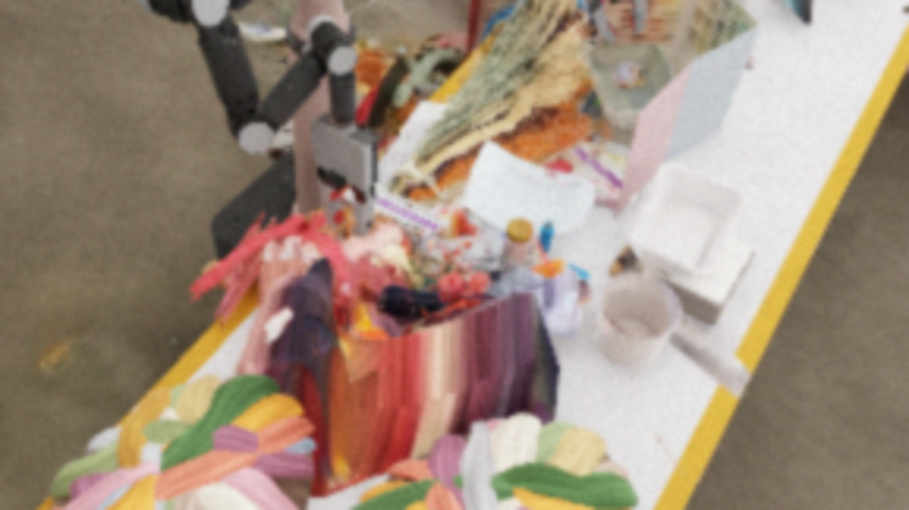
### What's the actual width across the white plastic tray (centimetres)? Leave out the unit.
20

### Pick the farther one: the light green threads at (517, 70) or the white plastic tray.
light green threads

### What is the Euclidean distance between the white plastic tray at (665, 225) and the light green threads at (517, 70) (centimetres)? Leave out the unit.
63

